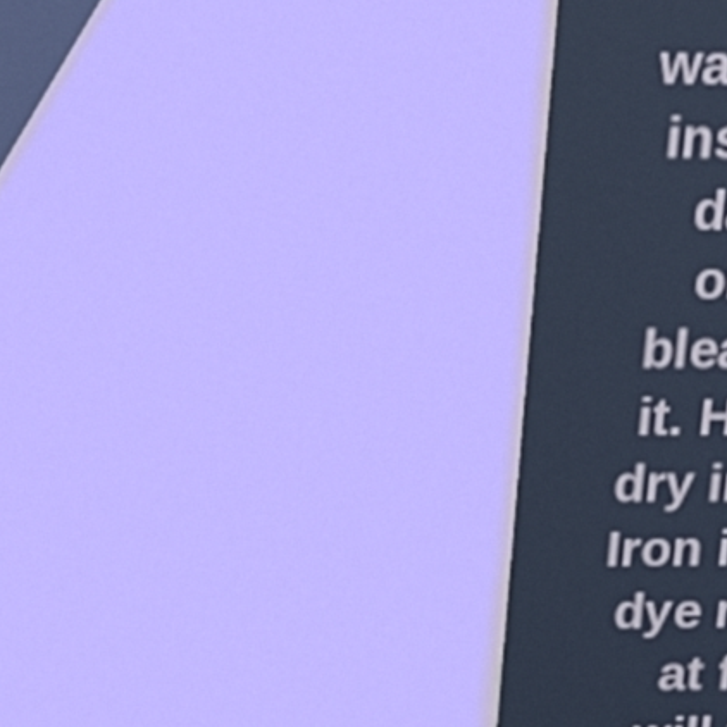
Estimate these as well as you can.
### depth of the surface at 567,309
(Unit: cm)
~19.0 cm

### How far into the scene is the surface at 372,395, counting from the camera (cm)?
~19.2 cm

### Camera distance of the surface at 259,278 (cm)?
~18.7 cm

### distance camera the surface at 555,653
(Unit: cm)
~20.0 cm

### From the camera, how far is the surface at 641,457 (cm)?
~19.6 cm

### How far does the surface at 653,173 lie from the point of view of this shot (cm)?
~18.7 cm

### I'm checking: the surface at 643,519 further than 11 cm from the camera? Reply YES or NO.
YES

